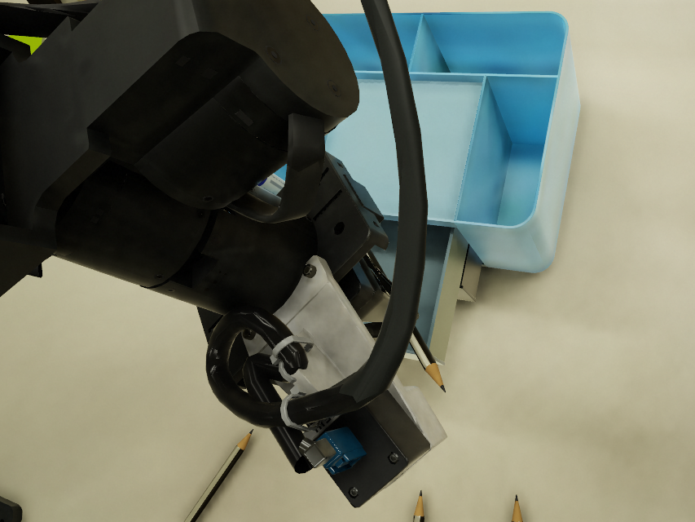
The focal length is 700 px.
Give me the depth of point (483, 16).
That's 449 mm.

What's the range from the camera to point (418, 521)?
464 mm from the camera.

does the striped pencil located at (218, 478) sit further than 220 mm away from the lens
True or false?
True.

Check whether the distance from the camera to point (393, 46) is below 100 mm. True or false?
False.

